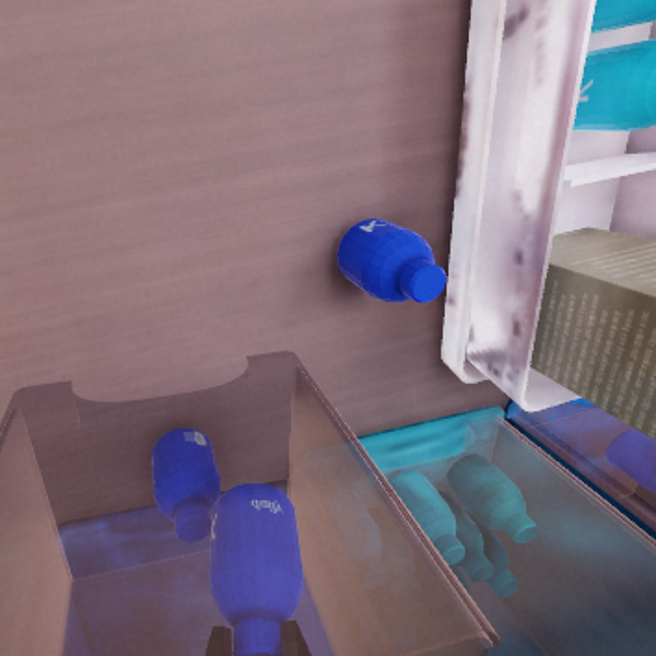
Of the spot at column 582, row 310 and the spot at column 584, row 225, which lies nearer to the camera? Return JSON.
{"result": "spot at column 582, row 310"}
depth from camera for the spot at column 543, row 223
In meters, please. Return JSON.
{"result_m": 0.154}
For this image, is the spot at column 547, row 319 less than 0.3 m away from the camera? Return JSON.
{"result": true}
